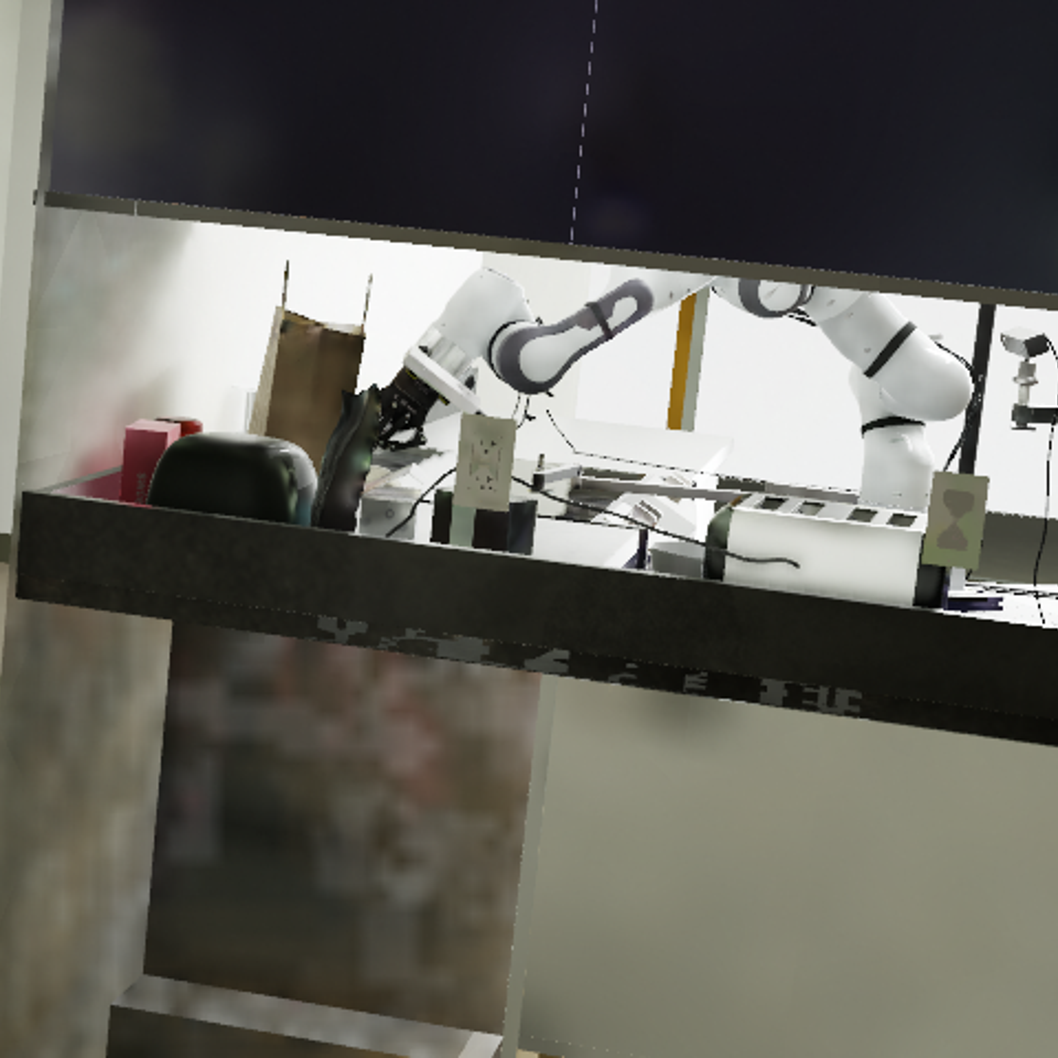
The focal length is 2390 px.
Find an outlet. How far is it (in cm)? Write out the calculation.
Position in the image: (490, 446)
Edge pixels: (480, 508), (489, 416)
Size in the image = sqrt((489 - 480)**2 + (508 - 416)**2) = 92 px
Physical size ~ 11.2 cm
Distance = focal length * physical size / size in the image = 2390 * 11.2 / 92 = 291.0 cm
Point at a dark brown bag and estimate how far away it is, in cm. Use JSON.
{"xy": [344, 468], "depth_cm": 298.6}
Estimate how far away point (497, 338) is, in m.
3.580
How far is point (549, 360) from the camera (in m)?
3.511
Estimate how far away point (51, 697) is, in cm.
321.6
